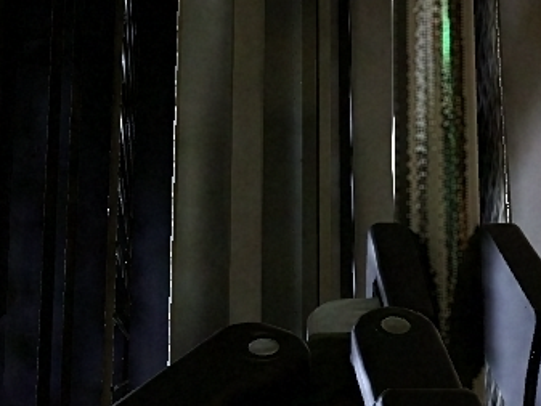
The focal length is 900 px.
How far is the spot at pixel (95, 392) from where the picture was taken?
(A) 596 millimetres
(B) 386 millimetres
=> (A) 596 millimetres
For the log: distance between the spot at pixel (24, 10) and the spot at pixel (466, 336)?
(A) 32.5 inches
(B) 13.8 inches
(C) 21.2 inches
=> (C) 21.2 inches
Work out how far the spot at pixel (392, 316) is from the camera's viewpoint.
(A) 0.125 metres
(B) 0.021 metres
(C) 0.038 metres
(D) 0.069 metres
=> (A) 0.125 metres
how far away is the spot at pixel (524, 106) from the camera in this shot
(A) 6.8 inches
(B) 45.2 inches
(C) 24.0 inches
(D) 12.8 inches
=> (D) 12.8 inches
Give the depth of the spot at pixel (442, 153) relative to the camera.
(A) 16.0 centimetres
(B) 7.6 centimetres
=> (A) 16.0 centimetres
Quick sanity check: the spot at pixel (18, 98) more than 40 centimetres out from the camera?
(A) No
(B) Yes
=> (B) Yes
